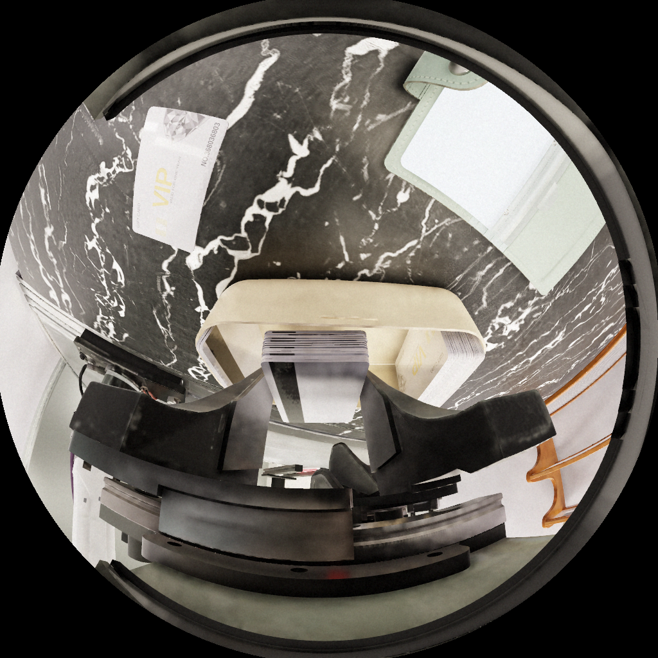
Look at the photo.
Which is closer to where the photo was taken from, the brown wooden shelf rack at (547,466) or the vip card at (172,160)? the vip card
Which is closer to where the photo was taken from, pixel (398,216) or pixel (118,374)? pixel (398,216)
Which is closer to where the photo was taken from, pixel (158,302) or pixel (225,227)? pixel (225,227)
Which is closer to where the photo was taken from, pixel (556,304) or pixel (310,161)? pixel (310,161)
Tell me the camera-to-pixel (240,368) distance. 155 millimeters
